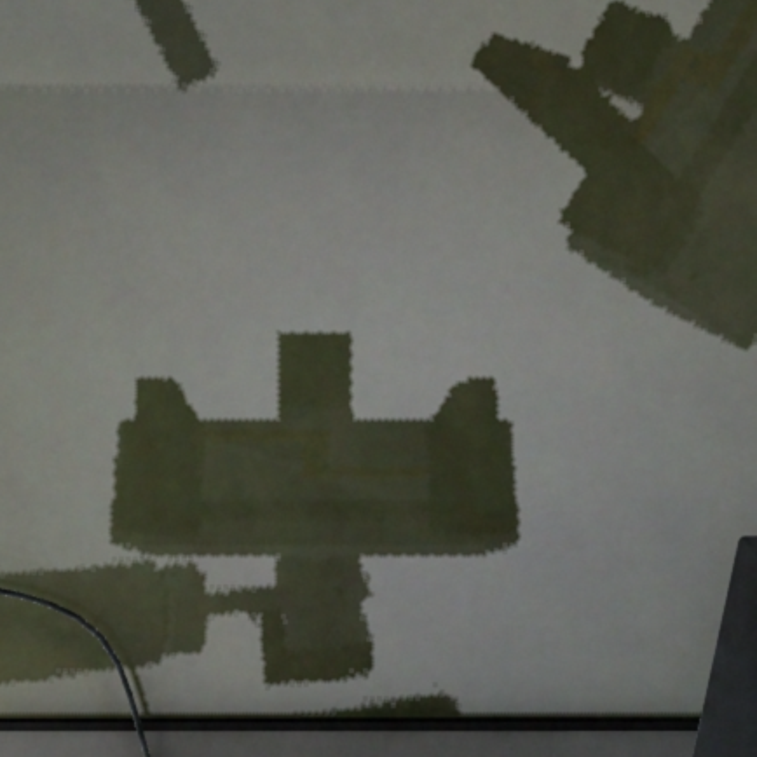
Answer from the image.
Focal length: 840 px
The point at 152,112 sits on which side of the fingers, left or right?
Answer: Left.
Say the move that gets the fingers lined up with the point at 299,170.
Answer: 3 mm left; 30 mm up.
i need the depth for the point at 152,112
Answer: 141 mm.
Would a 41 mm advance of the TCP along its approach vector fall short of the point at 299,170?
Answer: Yes.
